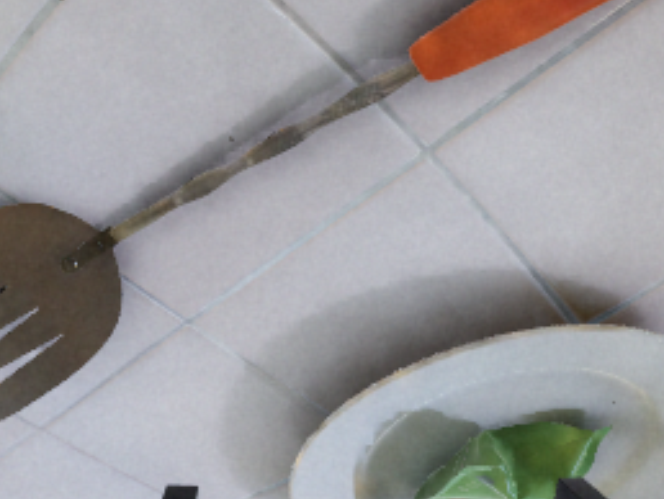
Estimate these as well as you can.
Prompt: Which one's further back, the spot at column 387, row 294 or the spot at column 147, row 119?
Response: The spot at column 387, row 294.

Prompt: Which one's further back, the spot at column 57, row 461 or the spot at column 415, row 309?
Response: The spot at column 57, row 461.

Prompt: Which one's further back, the spot at column 397, row 81 or the spot at column 523, row 348?
Response: The spot at column 523, row 348.

Prompt: Work out how far the spot at column 176, row 461 is from the camera's viewpoint. [millimeters]
Response: 322 millimeters.

